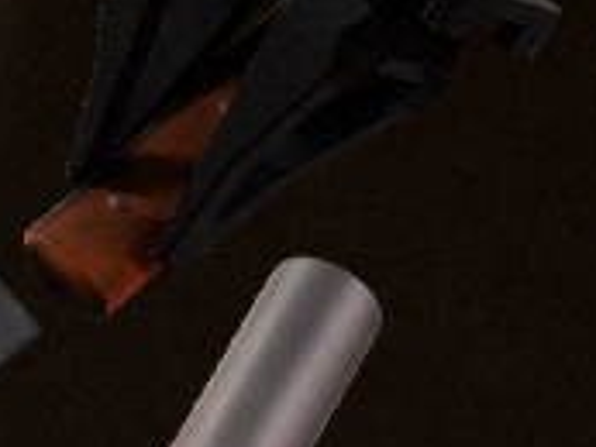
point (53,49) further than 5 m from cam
No
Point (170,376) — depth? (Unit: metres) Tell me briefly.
3.02 m or so.
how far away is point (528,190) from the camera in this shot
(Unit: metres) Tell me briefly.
Point (528,190) sits about 3.13 m away.
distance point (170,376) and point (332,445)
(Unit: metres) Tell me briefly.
Roughly 0.09 m in a straight line.
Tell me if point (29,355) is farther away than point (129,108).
Yes
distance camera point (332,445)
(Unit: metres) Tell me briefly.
It's roughly 2.99 m from the lens.
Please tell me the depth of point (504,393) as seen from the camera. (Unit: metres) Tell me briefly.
Somewhere near 3.02 m.
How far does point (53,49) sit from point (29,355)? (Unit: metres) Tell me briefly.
That's roughly 0.23 m.
